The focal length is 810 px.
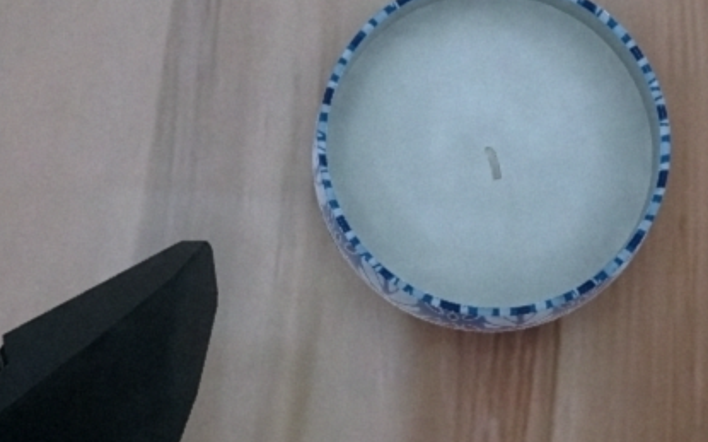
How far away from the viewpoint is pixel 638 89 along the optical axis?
0.14m

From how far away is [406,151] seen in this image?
14.0 centimetres

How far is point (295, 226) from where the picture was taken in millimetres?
168

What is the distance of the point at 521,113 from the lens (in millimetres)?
139

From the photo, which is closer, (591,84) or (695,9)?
(591,84)

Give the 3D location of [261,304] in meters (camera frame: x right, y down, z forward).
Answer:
(-0.018, 0.017, 0.167)

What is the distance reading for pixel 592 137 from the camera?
137 mm

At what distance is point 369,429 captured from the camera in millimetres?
162

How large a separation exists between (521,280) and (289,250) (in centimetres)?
5.2

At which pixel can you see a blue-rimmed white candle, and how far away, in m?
(509,144), 0.139 m

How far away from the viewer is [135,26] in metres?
0.18

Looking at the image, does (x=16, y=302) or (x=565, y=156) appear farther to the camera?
(x=16, y=302)

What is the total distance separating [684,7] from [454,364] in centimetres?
8.9

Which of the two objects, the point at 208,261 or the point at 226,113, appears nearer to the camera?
the point at 208,261

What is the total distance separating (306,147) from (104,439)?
0.09 m

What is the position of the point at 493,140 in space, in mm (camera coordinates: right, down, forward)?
(24, -14, 139)

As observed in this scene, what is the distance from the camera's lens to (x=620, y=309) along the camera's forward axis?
0.527ft
